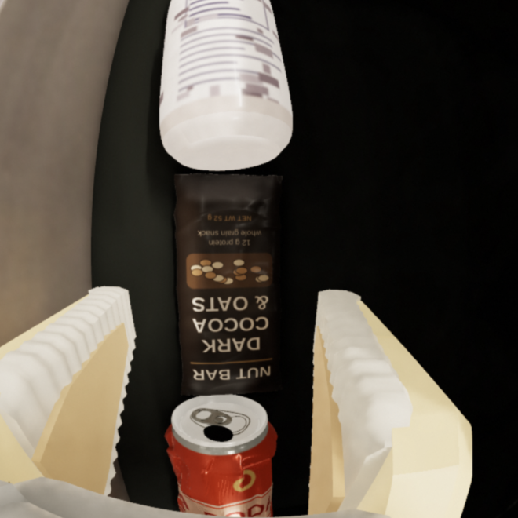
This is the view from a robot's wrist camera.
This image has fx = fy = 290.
the white plastic bottle at (209,52) fingertip range: 11 centimetres
side shift to align with the surface at (512,324): right by 29 centimetres
left-right and up-down from the gripper axis to the black snack bar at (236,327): right by 0 centimetres; down by 3 centimetres
fingertip-to-surface at (113,89) lateral offset: left by 8 centimetres
forward fingertip travel left to the black snack bar: 3 centimetres
the surface at (113,89) forward distance from tips along the gripper's pointing direction: 7 centimetres
